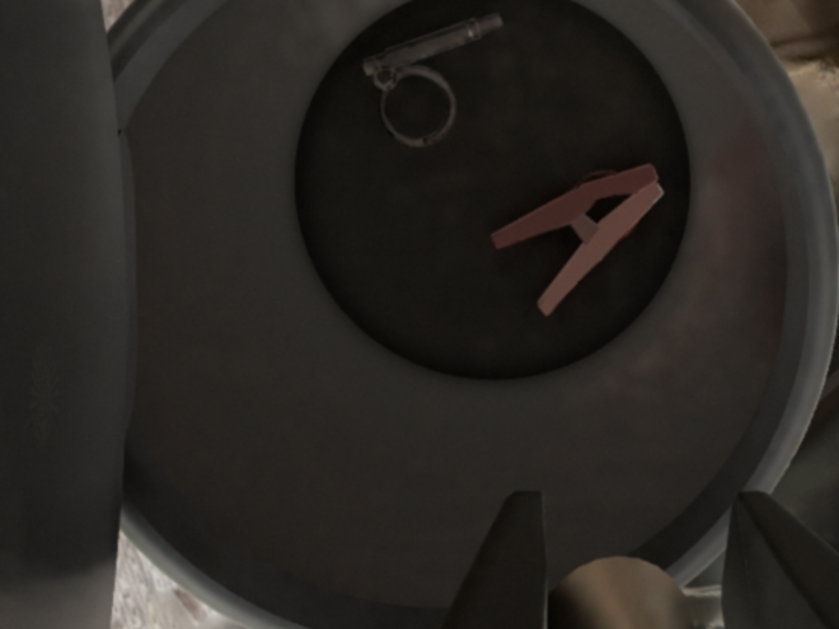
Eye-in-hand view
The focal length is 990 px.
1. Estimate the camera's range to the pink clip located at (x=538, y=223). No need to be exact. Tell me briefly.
That's 33 centimeters.
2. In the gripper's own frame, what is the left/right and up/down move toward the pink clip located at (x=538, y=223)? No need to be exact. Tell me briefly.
Shift 1 centimeter to the left and 8 centimeters down.
